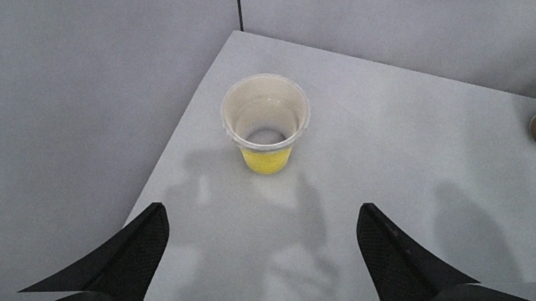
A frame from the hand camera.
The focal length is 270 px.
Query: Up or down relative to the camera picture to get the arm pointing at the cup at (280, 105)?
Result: up
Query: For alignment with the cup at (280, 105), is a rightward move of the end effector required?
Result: yes
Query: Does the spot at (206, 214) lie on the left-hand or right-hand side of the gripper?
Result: left
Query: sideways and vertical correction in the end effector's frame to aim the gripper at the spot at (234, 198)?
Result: 0.031 m left / 0.074 m down
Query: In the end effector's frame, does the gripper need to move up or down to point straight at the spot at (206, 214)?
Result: down
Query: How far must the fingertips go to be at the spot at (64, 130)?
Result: 0.148 m
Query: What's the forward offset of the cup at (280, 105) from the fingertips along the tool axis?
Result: 0.136 m
